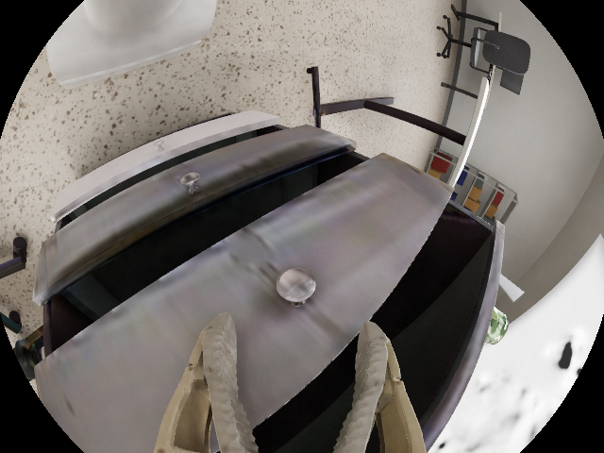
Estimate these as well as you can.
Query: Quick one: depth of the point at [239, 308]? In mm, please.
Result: 149
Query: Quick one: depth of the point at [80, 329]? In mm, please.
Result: 174
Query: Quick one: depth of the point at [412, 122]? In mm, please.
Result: 1003
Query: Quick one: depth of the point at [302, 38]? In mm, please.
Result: 690
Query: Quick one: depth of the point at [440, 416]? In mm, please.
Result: 87
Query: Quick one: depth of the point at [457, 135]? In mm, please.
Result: 850
